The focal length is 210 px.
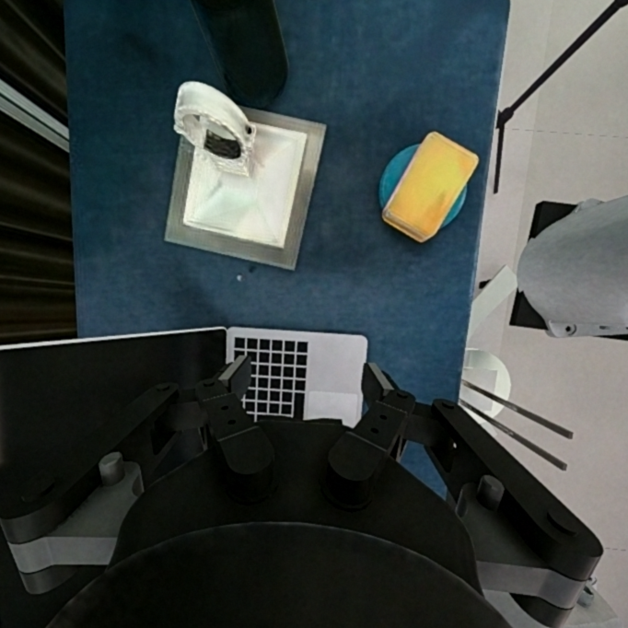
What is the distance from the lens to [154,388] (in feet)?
0.31

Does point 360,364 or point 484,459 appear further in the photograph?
point 360,364

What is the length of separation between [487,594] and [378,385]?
0.45 m

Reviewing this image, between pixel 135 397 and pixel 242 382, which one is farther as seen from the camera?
pixel 135 397

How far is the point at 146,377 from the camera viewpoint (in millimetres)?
204

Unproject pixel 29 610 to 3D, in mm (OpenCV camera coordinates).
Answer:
(-205, 214, 132)

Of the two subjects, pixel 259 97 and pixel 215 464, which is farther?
pixel 259 97

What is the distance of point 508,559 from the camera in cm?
4.7

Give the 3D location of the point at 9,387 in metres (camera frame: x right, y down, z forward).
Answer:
(-0.195, 0.048, 0.127)

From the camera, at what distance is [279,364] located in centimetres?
31.0

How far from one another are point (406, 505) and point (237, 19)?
40.0cm

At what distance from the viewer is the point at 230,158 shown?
258mm

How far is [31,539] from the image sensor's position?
0.04 m

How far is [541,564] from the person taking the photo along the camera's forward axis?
0.155ft

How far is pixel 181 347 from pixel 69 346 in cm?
9.3

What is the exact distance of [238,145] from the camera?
0.25 metres

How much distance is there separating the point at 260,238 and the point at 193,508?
1.013ft
